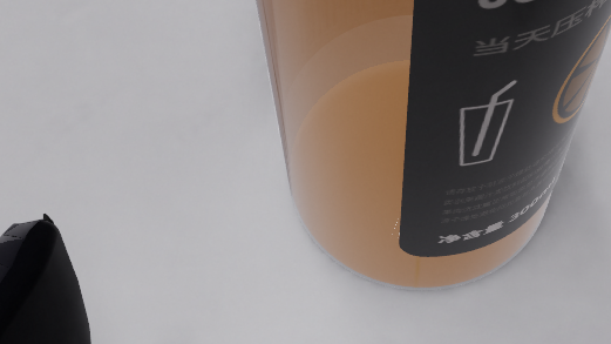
[request] The surface at (242, 258) or the surface at (593, 12): which one is nearer the camera?
[reply] the surface at (593, 12)
[request] Of the surface at (58, 72) and the surface at (248, 292), which sits deeper in the scene?
[reply] the surface at (58, 72)
[request] Which of these is closer to the viewer: the surface at (4, 342) or the surface at (381, 336)?
[reply] the surface at (4, 342)
[request] Quick check: how far is the surface at (242, 258) from the surface at (248, 292)?
[reply] 0.3 in
[request] What's the camera's distance to the surface at (26, 55)?
[reply] 7.8 in
